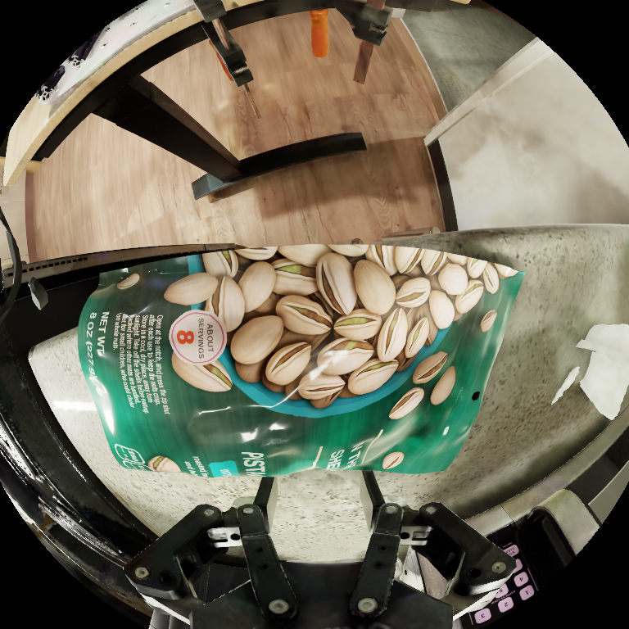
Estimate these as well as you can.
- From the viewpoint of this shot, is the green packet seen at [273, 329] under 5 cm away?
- no
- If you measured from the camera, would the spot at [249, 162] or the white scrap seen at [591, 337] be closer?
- Looking at the spot at [249, 162] and the white scrap seen at [591, 337], the camera sits closer to the white scrap seen at [591, 337].
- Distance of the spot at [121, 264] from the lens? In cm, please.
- The distance between the lens and the spot at [121, 264] is 32.4 cm.
